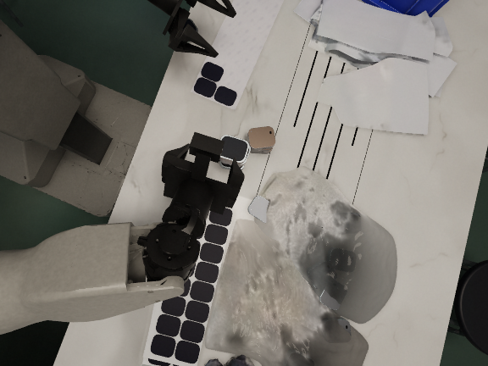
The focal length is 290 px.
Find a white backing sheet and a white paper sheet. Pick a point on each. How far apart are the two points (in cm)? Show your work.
White backing sheet: pixel (252, 24), depth ~ 72.9 cm
White paper sheet: pixel (379, 90), depth ~ 68.7 cm
Gap in the image plane ~ 34.5 cm
Depth gap = 72.9 - 68.7 = 4.2 cm
Straight-line distance = sqrt(gap in the image plane**2 + depth gap**2) = sqrt(34.5**2 + 4.2**2) = 34.8 cm
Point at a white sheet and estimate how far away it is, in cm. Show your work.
Location: (348, 17)
Opposite edges: (319, 19), (435, 36)
Size in the image = sqrt((435 - 319)**2 + (36 - 19)**2) = 117 px
Actual size ~ 28.6 cm
Depth = focal length * actual size / size in the image = 290 * 28.6 / 117 = 70.9 cm
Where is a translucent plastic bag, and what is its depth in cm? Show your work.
Location: (364, 264)
Opposite edges: (263, 187), (389, 297)
Size in the image = sqrt((389 - 263)**2 + (297 - 187)**2) = 167 px
Actual size ~ 37.0 cm
Depth = focal length * actual size / size in the image = 290 * 37.0 / 167 = 64.3 cm
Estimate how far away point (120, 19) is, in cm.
152.5
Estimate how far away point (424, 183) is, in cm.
68.9
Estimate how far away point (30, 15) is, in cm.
151.7
